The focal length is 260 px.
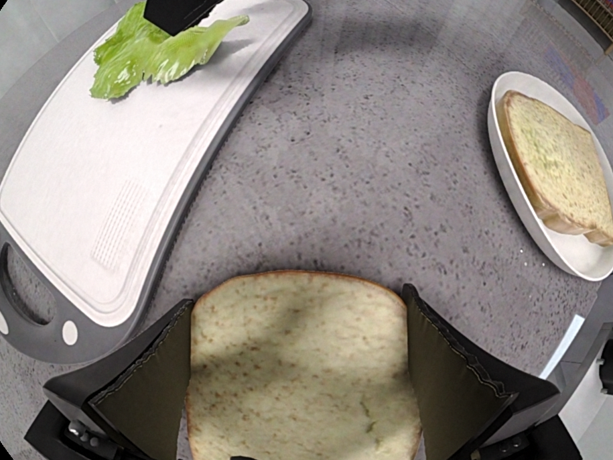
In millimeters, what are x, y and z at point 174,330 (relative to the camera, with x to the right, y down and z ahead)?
(-49, 38, 85)

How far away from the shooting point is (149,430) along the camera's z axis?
5.6 centimetres

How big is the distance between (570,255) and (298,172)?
7.86 inches

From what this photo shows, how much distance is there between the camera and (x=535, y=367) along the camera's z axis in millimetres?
105

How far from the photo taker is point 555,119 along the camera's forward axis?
13.0 centimetres

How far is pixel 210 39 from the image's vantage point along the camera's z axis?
0.428 feet

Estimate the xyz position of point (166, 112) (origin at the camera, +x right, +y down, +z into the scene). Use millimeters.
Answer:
(-88, -73, 137)

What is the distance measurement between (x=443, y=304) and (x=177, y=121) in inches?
7.08

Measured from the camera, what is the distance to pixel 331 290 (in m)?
0.10

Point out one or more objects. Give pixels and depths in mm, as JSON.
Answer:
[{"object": "green lettuce", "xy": [124, 51], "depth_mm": 145}]

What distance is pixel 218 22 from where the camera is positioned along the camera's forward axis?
127mm

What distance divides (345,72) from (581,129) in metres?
0.23

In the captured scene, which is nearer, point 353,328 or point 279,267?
point 353,328

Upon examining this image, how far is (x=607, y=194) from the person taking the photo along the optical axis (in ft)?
0.38

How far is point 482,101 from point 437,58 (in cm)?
5.3

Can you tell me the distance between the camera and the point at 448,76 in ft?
0.53

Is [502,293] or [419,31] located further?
[419,31]

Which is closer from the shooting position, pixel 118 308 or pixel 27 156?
pixel 118 308
